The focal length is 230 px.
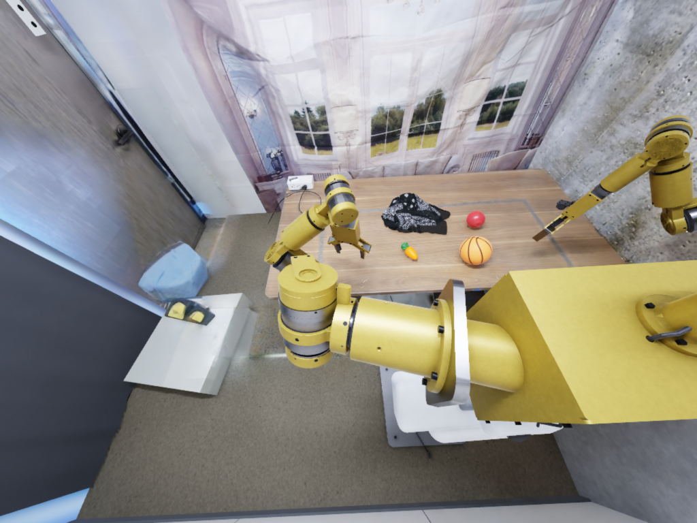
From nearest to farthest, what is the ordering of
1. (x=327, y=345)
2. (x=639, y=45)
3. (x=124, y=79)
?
(x=327, y=345), (x=639, y=45), (x=124, y=79)

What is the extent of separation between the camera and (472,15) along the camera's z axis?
0.77 meters

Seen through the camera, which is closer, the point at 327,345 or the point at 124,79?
the point at 327,345

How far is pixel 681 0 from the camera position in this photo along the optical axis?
748mm

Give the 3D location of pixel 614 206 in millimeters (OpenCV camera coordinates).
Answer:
(1129, -232, 955)

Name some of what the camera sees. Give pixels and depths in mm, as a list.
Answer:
- black bandana [396,216]: 1048 mm
- light blue bin [172,269]: 1669 mm
- white power strip box [304,182]: 1242 mm
- orange basketball [482,247]: 863 mm
- white block [199,366]: 1398 mm

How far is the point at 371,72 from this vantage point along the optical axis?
0.86 m

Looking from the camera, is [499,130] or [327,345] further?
[499,130]

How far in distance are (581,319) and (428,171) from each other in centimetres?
121.6

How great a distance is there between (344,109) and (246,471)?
1930 millimetres

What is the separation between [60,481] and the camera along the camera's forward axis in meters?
1.12

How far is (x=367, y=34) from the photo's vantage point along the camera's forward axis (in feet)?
2.56

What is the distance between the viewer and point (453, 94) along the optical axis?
3.242 feet

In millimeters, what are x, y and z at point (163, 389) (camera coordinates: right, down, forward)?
(-1249, 859, 1518)

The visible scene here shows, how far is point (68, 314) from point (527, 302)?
1.93 metres

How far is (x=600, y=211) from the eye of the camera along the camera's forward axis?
1.01 m

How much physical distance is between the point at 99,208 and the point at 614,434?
9.728 feet

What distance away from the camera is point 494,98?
3.412 ft
